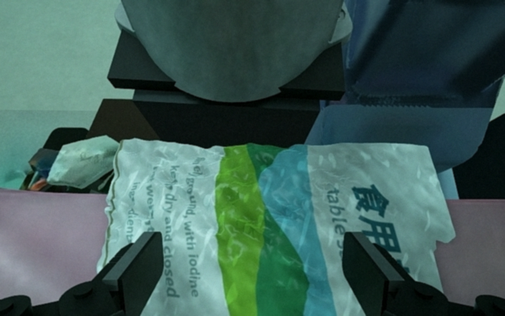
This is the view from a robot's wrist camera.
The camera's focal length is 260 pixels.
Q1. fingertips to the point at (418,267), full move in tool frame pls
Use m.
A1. Move 0.094 m right, 0.023 m down and 0.015 m forward.

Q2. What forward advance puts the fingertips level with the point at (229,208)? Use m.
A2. I'd say 0.017 m.

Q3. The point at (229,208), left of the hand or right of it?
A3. Left, as far as I can tell.

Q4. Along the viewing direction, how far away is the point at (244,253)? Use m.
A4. Around 0.136 m.

